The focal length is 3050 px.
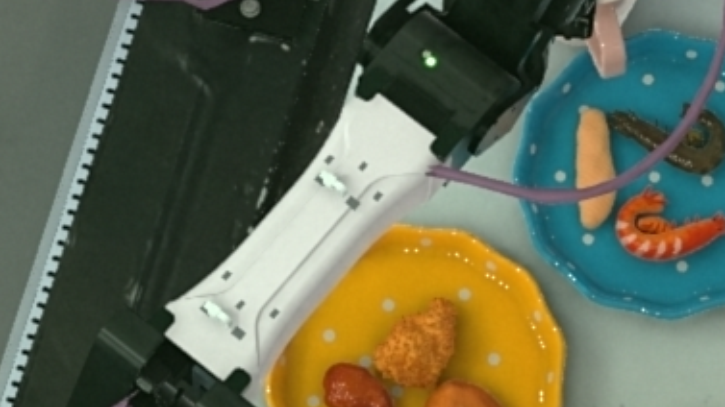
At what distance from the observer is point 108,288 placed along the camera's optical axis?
79.44 inches

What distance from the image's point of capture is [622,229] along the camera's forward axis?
200.0cm

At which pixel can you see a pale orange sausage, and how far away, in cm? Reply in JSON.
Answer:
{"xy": [595, 119], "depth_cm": 202.5}

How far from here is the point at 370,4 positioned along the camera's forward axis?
2.086m

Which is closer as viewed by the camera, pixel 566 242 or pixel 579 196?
pixel 579 196

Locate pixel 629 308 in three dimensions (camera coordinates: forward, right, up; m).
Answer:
(1.983, 0.174, -0.068)

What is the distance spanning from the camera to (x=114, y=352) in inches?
62.61

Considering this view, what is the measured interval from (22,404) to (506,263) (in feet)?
1.080

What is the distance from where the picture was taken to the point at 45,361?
2.006 metres

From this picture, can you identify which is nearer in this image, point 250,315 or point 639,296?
point 250,315

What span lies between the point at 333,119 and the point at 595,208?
0.191m

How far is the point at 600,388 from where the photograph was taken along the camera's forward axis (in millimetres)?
1995

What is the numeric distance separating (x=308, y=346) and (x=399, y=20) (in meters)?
0.371

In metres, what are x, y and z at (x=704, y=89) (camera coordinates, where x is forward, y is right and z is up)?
(1.635, 0.184, 0.061)

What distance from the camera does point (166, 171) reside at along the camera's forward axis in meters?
2.039

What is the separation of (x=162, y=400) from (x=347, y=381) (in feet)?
1.280

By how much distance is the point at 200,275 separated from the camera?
6.623 feet
